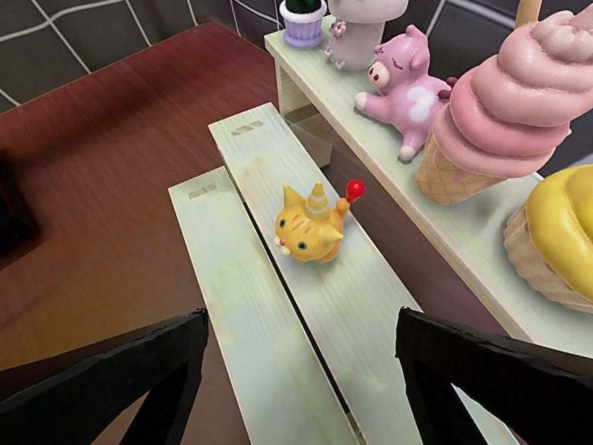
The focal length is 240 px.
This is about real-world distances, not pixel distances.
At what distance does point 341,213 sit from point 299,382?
0.132 m

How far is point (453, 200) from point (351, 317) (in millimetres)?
88

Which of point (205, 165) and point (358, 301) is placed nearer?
point (358, 301)

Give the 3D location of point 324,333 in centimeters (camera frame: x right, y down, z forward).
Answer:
(1.6, 6.4, 14.4)

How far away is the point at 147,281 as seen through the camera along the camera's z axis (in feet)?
0.875

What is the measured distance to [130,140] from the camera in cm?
35.2

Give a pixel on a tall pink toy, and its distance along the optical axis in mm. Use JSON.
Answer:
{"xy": [470, 141], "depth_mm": 74}

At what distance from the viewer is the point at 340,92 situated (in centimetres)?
14.4

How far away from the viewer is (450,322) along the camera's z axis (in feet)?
0.178

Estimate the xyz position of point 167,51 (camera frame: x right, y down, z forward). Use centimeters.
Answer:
(-25.8, -34.5, 44.7)

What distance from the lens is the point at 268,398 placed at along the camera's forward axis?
182 millimetres

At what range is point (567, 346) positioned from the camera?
8.7 cm

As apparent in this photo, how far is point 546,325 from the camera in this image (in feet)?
0.294

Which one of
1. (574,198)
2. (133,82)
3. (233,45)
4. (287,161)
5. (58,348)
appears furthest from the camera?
(233,45)

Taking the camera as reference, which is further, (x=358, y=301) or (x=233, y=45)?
(x=233, y=45)

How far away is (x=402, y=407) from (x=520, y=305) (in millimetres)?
80

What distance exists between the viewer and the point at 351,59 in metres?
0.144

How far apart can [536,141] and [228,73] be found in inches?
18.58
